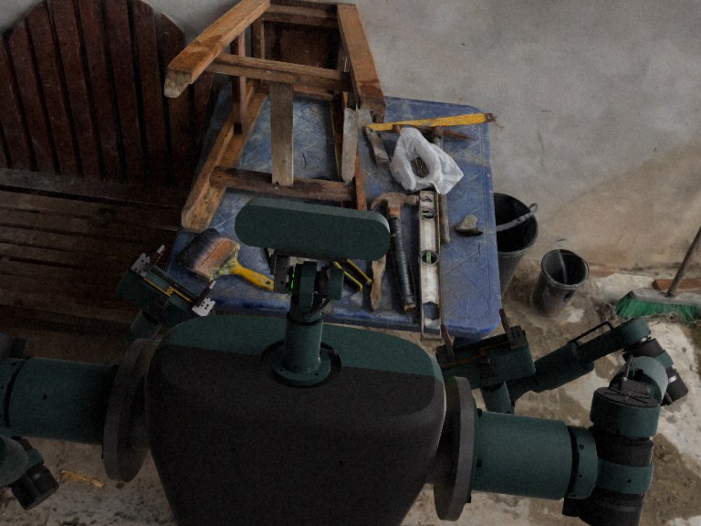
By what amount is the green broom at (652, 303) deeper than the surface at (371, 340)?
around 154 centimetres

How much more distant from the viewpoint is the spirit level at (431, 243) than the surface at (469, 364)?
around 51 centimetres

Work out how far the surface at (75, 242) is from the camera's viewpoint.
around 203 centimetres

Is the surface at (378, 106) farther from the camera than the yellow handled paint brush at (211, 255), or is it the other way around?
the yellow handled paint brush at (211, 255)

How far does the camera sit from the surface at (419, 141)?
around 175 centimetres

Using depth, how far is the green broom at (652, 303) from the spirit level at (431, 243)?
around 114 centimetres

